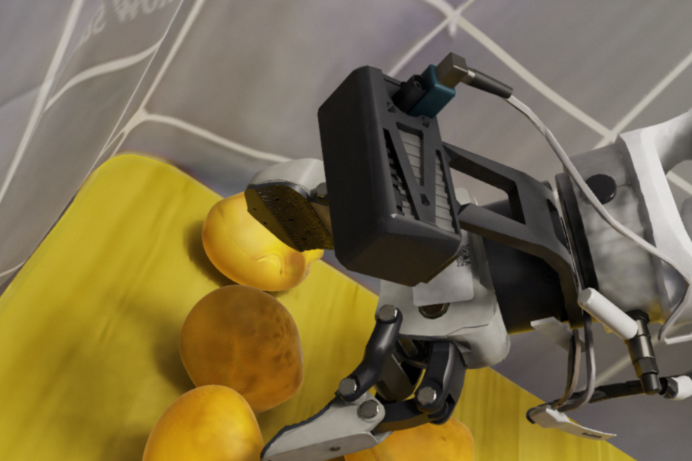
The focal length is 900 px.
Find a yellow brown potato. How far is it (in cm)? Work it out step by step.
Location: (230, 330)
Edge pixels: (185, 319), (303, 372)
Size in the image = √((303 − 185)² + (372 − 319)²) = 129 px
Physical size ≈ 7.7 cm
Distance = focal length × physical size / size in the image = 900 × 7.7 / 129 = 53.7 cm
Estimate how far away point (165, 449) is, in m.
0.418
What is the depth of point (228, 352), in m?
0.505
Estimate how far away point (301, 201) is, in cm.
41.2
